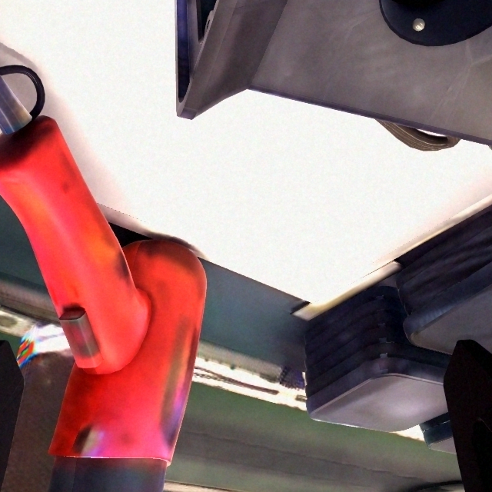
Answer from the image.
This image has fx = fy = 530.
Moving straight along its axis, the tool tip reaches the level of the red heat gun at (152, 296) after 18.3 cm.
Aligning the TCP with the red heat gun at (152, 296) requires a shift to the left.
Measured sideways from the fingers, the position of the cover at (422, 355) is 14.7 cm right.
